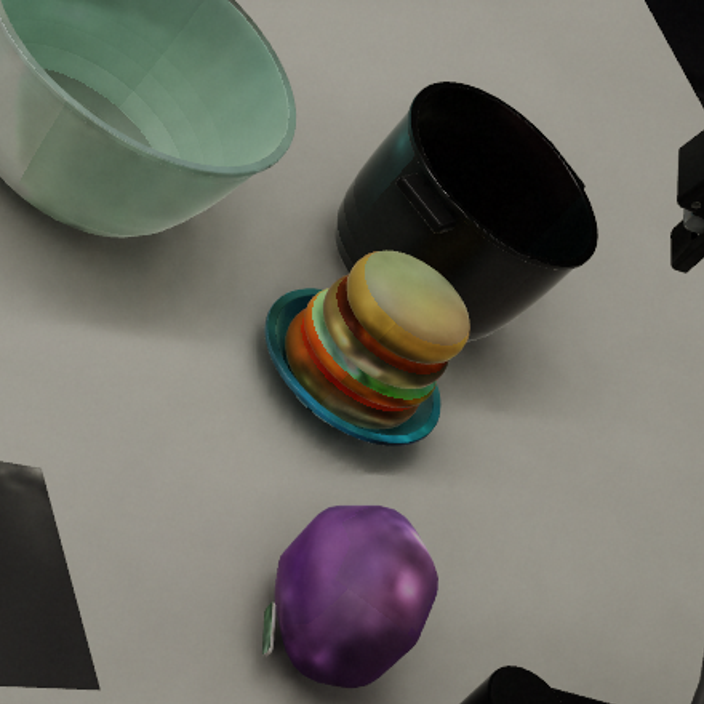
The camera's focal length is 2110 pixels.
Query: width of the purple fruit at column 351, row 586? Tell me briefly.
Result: 66 mm, roughly.
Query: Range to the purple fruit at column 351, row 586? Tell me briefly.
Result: It's about 844 mm away.
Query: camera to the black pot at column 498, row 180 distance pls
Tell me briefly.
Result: Estimated at 1123 mm.
